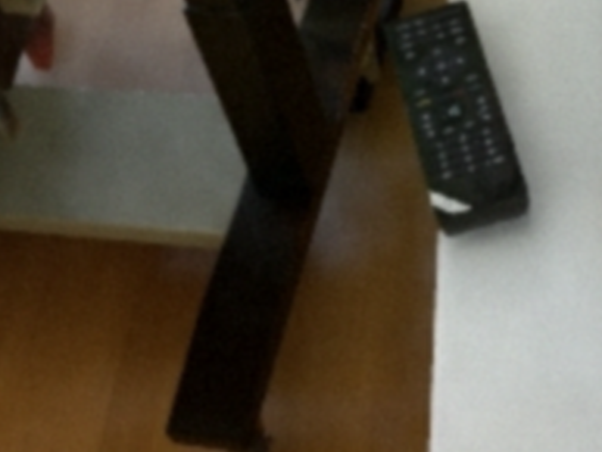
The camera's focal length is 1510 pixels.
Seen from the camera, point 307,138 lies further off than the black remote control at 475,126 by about 0.66 metres.
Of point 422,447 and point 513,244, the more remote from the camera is point 422,447.
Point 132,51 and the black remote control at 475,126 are 1.12 metres apart.
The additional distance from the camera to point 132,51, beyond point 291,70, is 0.46 metres.
